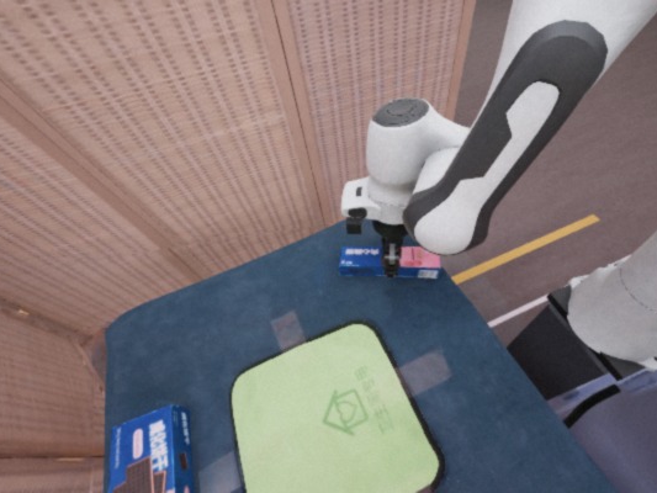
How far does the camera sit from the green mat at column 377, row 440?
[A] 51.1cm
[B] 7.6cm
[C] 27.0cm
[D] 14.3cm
A

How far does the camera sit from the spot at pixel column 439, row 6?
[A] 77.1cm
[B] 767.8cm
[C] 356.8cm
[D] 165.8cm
A

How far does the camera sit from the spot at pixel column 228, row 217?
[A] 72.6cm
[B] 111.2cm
B

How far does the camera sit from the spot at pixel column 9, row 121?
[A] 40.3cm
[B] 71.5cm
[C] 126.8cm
B

